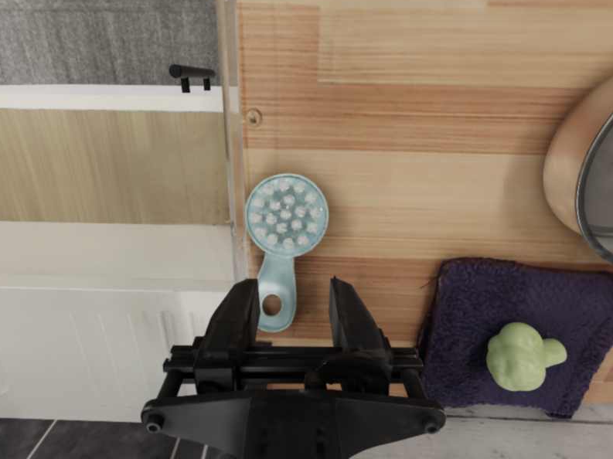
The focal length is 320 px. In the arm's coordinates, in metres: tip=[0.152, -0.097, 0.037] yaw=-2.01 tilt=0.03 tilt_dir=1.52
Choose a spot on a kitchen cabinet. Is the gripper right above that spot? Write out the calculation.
Kitchen cabinet: pixel (69, 100)
Going straight down, the gripper lands at: (293, 280)
Error right in the image ≈ -0.190 m
Error up in the image ≈ 0.089 m
Image right, in the arm's axes = (cos(yaw), sin(yaw)) = (cos(-2.01), sin(-2.01)) = (-0.425, -0.905)
Image up, in the arm's axes = (-sin(yaw), cos(yaw)) = (0.905, -0.425)
Move = error right · image right + error up · image up = -0.190 · (-0.425, -0.905) + 0.089 · (0.905, -0.425) = (0.161, 0.134) m
Target = tip + move = (0.152, -0.097) + (0.161, 0.134) = (0.313, 0.037) m
Distance to move = √(0.161² + 0.134²) = 0.209 m
Lined up (within 0.02 m)? 0.209 ≥ 0.02, so no
